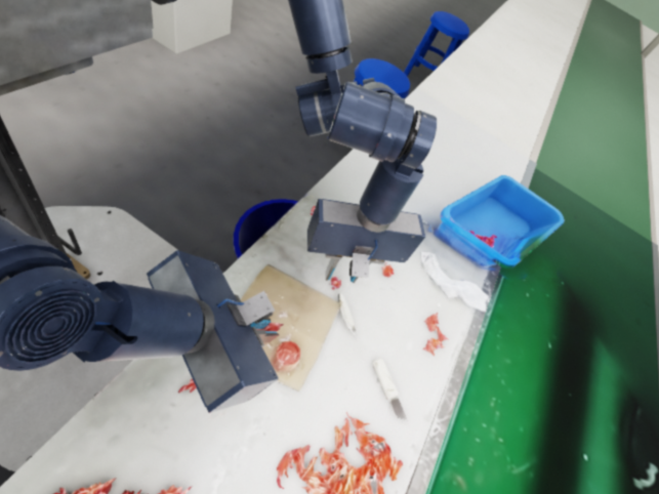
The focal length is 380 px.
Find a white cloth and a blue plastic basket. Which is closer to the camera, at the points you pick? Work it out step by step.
White cloth: pixel (436, 274), depth ≈ 77.0 cm
Blue plastic basket: pixel (493, 202), depth ≈ 98.1 cm
Comparison: 77.0 < 98.1
Closer: white cloth
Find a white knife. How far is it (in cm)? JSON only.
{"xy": [381, 369], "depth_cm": 61.8}
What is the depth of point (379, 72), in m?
1.912
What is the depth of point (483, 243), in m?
0.773
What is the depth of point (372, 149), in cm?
41.9
